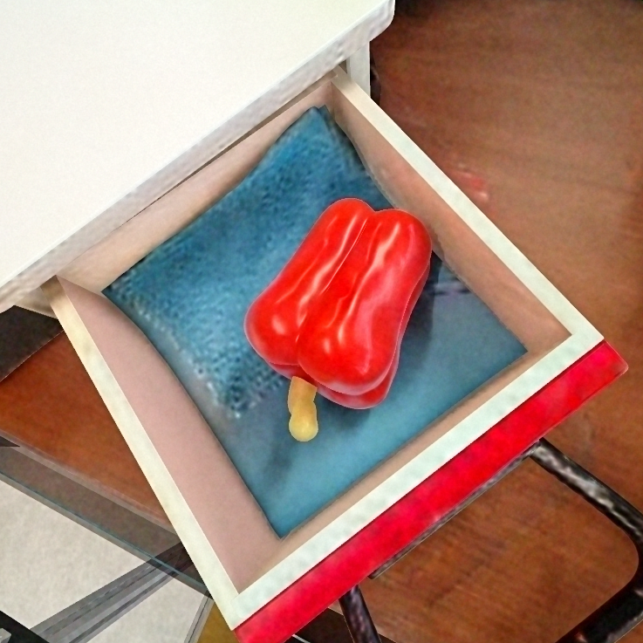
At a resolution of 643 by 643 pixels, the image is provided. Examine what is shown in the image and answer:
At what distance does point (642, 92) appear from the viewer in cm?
21.0

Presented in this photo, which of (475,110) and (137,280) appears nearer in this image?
(137,280)

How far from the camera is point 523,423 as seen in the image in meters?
0.10

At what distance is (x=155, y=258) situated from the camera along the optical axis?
146 mm

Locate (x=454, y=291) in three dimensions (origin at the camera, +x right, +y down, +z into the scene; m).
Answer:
(0.043, -0.010, 0.140)

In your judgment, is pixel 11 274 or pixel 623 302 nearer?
pixel 11 274

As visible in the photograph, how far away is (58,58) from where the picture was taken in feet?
0.41

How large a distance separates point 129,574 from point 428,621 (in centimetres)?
28.4

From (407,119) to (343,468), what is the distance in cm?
17.5

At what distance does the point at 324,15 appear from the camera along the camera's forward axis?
11.7 centimetres

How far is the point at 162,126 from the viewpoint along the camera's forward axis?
0.11 meters

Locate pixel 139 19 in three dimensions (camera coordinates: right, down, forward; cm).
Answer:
(-5.3, -8.8, 12.4)

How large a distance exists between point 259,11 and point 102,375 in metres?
0.11

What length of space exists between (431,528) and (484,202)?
0.480 ft

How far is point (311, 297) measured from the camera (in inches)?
4.66

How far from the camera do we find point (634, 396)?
0.18 m

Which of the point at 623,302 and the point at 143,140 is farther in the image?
the point at 623,302
